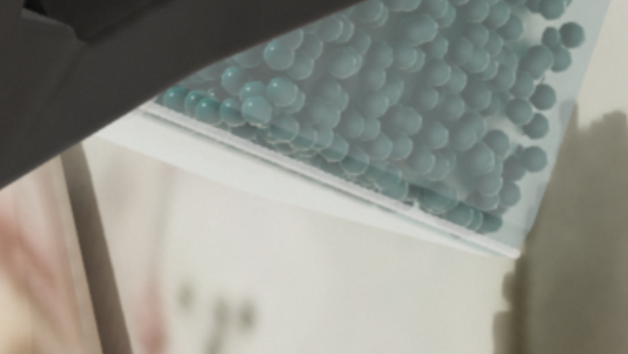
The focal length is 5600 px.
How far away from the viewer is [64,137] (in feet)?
1.617

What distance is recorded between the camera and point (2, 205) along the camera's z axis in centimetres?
64.8

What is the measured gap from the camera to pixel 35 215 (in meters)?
0.649

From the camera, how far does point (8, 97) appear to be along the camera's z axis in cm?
48.1

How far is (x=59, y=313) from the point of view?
642 mm

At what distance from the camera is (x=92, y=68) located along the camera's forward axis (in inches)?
19.49
